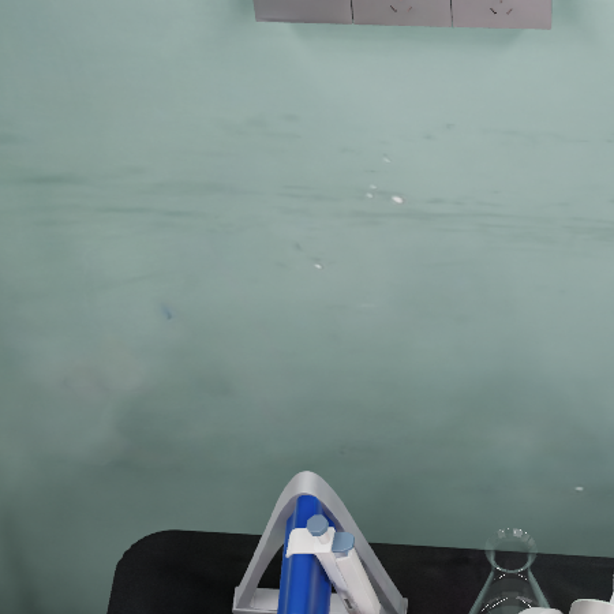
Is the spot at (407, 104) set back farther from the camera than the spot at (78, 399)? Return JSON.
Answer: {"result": false}
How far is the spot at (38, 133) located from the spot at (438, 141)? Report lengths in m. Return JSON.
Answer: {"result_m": 0.39}
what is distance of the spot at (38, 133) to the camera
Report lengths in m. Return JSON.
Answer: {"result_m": 2.49}
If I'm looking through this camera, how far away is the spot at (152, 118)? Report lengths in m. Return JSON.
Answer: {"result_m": 2.46}
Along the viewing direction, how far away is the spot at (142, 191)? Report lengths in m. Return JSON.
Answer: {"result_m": 2.55}
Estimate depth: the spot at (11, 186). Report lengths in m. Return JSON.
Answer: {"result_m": 2.57}
